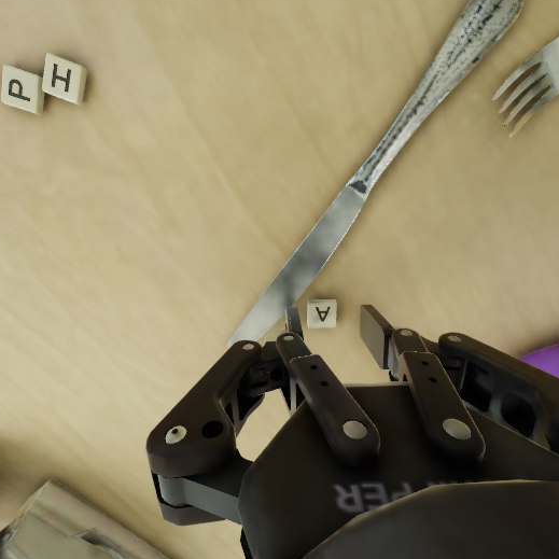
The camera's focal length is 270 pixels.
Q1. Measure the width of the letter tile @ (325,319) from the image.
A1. The span of the letter tile @ (325,319) from edge to edge is 1.9 centimetres.

